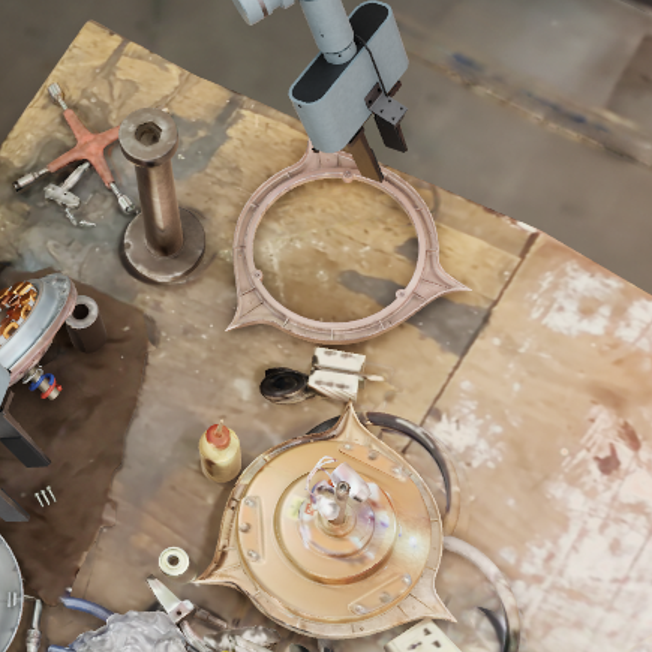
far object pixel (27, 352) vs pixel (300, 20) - Pixel (300, 20).
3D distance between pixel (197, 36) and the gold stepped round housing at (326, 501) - 5.1 feet.
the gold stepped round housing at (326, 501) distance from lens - 7.6 feet.
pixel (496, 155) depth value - 11.9 feet.
